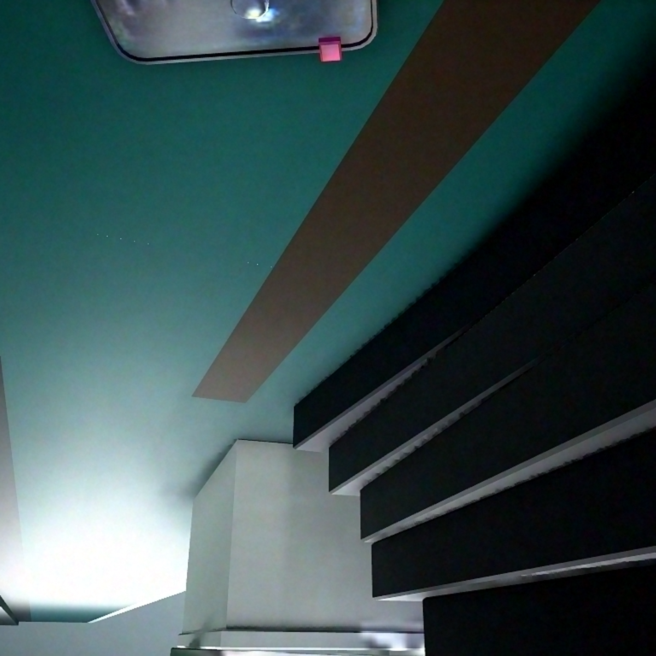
What's the z-distance of the black tray at (570, 424) from the camera? Give it in m. -> 0.22 m.
Need depth of pixel (219, 360) from the camera. Give it in m. -> 0.43 m.
Find the distance between pixel (460, 329) and the camera. Give it in m. -> 0.31 m.
Along the viewing direction, how far away is pixel (401, 565)? Give it in m. -> 0.38 m.
